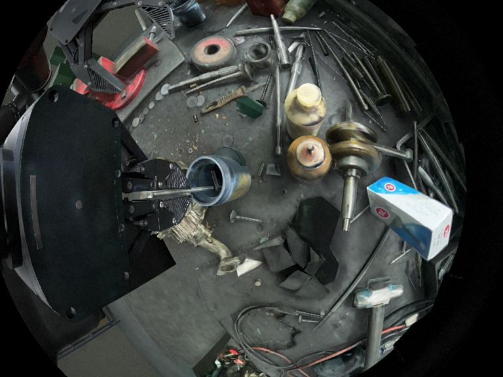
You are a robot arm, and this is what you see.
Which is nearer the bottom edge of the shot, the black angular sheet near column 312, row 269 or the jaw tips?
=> The black angular sheet near column 312, row 269 is nearer the bottom of the shot than the jaw tips.
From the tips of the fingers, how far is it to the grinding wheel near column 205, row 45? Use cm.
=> The grinding wheel near column 205, row 45 is 34.3 centimetres away.
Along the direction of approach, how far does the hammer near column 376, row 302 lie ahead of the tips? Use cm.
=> Approx. 4.4 centimetres.
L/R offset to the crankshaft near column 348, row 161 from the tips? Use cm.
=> Close to 20.7 centimetres right.
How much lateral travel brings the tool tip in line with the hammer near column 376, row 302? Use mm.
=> Just about 299 millimetres right.
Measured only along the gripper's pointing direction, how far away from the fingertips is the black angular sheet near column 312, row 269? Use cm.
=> Looks like 7.5 centimetres.
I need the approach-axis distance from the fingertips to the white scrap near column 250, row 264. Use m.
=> 0.138 metres ahead.
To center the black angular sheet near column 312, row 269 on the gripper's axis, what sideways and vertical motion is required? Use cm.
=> It's 17.3 centimetres right and 12.7 centimetres down in the gripper's frame.
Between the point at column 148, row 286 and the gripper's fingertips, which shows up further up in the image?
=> The gripper's fingertips are further up in the image.
